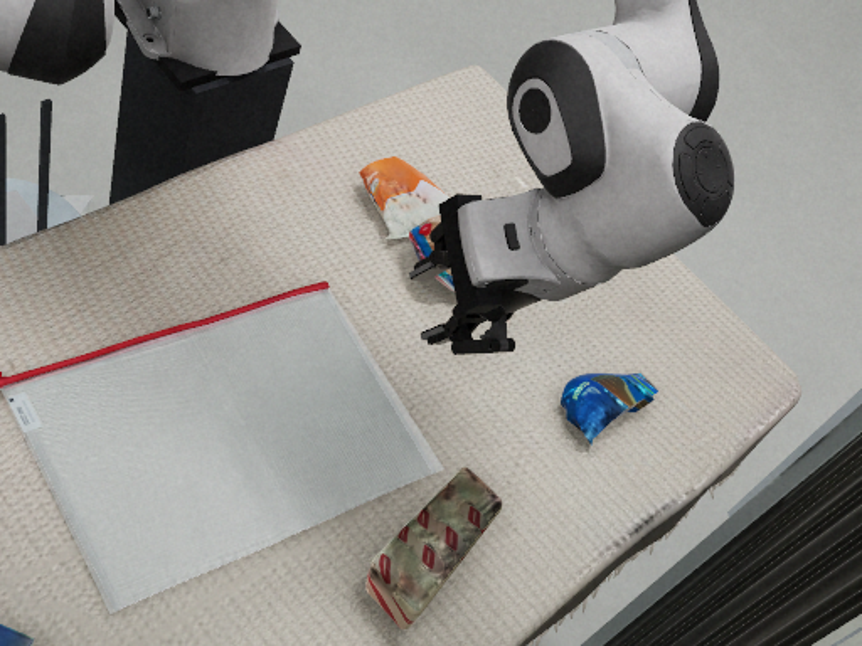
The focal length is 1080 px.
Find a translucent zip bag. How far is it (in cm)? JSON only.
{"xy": [194, 485], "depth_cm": 94.0}
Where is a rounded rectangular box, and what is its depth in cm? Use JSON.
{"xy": [445, 517], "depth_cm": 94.6}
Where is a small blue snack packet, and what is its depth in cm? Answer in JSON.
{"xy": [613, 397], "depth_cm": 110.0}
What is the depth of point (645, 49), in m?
0.79
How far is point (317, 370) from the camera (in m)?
1.05
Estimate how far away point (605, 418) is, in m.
1.09
